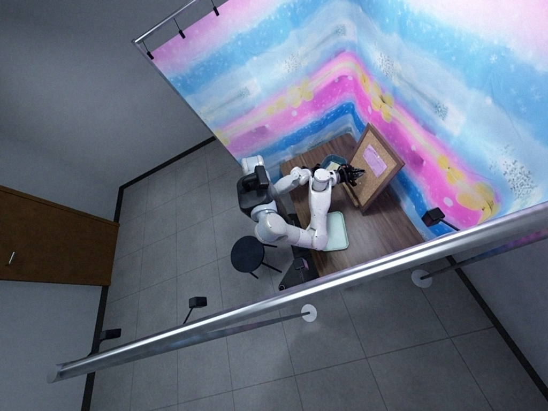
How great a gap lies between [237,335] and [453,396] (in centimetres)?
165.3

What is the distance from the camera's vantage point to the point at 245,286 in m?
2.128

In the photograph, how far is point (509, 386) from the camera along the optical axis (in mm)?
1251

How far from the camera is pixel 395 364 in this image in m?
1.475

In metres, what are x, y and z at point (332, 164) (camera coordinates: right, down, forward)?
(0.424, -0.299, 1.467)

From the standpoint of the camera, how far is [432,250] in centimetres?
19.2

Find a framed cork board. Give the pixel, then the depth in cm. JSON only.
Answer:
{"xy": [383, 150], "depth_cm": 96.6}

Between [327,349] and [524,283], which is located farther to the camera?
[327,349]

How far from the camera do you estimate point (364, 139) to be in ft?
3.547

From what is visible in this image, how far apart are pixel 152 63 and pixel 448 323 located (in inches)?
96.42

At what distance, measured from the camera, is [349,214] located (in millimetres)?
1287

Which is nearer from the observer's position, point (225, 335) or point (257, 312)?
point (257, 312)

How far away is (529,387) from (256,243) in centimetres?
194.8

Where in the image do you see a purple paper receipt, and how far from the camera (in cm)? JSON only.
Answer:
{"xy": [367, 154], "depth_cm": 107.4}

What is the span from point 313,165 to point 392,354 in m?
1.535

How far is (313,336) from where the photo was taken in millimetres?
1728

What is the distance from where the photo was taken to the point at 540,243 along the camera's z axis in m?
0.841

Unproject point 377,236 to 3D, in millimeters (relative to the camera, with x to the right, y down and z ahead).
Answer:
(603, 180, 1177)

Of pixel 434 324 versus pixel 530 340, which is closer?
pixel 530 340
